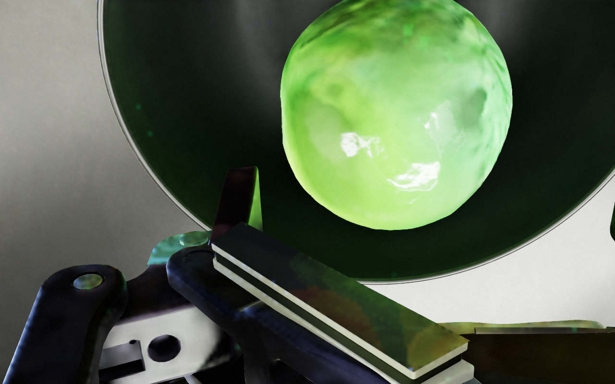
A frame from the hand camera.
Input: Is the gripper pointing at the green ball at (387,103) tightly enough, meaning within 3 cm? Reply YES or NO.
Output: YES
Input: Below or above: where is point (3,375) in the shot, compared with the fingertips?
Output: Point (3,375) appears below the fingertips in the shot.
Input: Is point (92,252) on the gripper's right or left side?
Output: Should be left.
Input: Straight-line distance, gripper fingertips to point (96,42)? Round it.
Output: It measures 16 cm.
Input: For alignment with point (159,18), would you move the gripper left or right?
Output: Left for point (159,18).
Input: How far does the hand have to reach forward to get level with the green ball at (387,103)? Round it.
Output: 3 cm or so.
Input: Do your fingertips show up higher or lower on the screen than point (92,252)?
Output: In the photo, the fingertips appear higher than point (92,252).
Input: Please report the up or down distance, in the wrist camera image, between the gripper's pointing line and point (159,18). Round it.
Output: 3 cm up.
